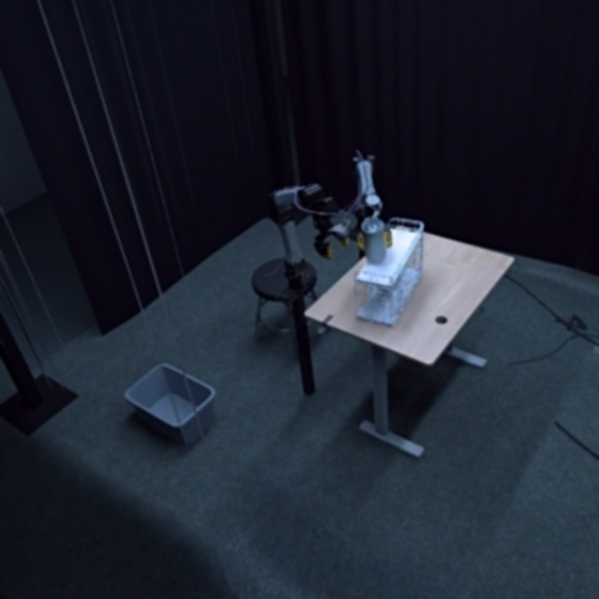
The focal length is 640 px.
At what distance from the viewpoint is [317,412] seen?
3135mm

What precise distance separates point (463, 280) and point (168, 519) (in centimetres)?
163.5

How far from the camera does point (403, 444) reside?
2.881m

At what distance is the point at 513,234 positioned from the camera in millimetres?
3924

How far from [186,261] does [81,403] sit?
119.7 cm

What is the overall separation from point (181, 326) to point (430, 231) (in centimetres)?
175.4

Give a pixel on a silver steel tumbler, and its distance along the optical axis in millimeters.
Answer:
(376, 251), 2527 millimeters

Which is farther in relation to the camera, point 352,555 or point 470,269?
point 470,269

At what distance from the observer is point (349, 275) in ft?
9.448

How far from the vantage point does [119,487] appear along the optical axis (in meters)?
2.899

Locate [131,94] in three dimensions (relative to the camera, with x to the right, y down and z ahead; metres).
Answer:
(-0.896, -1.096, 3.417)

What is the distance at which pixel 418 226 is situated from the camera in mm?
4293

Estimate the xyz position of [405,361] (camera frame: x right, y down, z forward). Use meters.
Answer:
(0.556, 0.326, 3.350)

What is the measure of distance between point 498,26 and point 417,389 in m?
1.894

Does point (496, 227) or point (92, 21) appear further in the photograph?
point (496, 227)

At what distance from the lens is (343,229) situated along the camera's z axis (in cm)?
238.0

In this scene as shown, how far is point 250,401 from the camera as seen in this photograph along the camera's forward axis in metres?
3.238

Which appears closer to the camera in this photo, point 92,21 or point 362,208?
point 362,208
